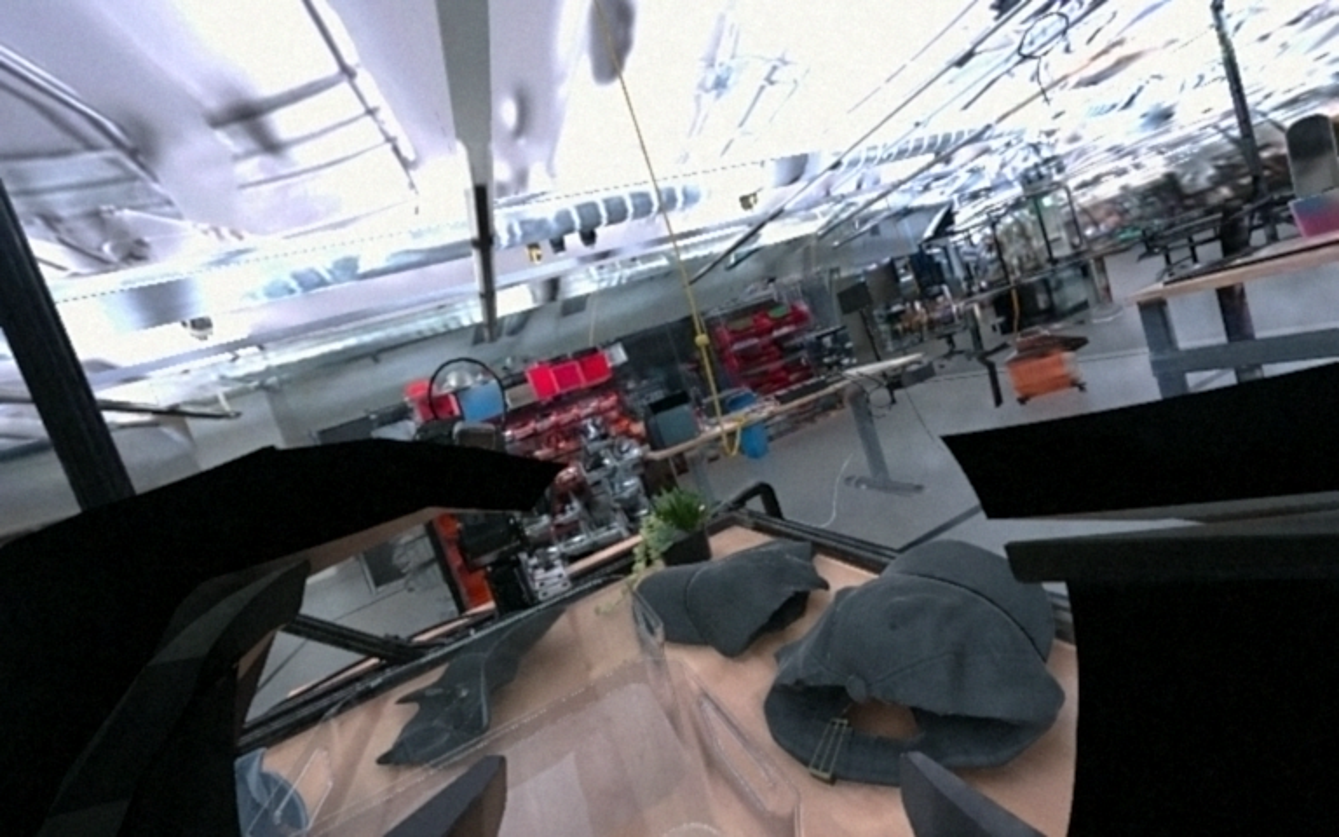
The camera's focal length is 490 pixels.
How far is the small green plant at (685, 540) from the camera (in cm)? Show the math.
Real size ≈ 10.1 cm
Opposite edges: (643, 527), (711, 548)
Apparent size = √((711 − 643)² + (548 − 527)²) = 71 px
Depth = focal length × real size ÷ apparent size = 490 × 10.1 ÷ 71 = 69.7 cm
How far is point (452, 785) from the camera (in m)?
0.088
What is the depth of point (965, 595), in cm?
33.9
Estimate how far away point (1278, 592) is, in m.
0.013
